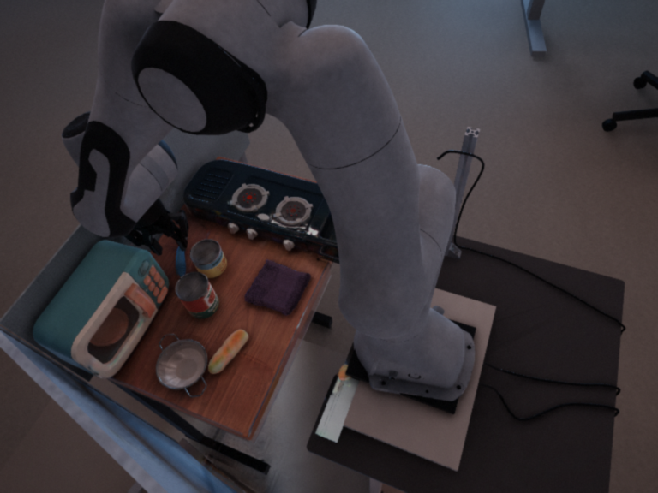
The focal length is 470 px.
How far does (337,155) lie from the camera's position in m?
0.451

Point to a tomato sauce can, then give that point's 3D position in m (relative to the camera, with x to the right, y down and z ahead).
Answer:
(194, 290), at (-0.264, 0.086, 0.929)

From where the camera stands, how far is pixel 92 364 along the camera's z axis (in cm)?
84.6

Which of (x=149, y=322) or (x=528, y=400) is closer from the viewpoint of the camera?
(x=528, y=400)

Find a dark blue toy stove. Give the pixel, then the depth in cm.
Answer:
(272, 200), 108.6 cm

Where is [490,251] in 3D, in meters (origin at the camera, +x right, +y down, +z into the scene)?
(0.349, 0.010, 1.024)

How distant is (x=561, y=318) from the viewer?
3.040ft

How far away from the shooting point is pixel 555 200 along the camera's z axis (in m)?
1.970

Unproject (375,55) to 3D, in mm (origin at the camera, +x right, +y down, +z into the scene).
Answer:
(257, -1054, 2610)

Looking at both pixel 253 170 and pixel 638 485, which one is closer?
pixel 253 170

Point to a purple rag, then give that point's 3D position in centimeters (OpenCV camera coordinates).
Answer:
(284, 298), at (-9.1, 10.6, 97.3)

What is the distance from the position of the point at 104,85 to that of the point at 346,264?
34.2 centimetres

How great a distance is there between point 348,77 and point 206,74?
11.8cm

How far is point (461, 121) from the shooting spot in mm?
2273

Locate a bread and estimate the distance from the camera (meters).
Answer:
(225, 359), 0.902 meters

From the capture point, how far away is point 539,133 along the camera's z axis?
2.193 metres

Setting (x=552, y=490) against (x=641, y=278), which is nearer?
(x=552, y=490)

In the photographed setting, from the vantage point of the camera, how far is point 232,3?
1.313ft

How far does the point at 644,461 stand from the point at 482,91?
1.730 meters

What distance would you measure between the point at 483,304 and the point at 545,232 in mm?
1105

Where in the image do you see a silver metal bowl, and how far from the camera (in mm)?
(181,374), 911 mm

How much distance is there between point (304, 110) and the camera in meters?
0.426
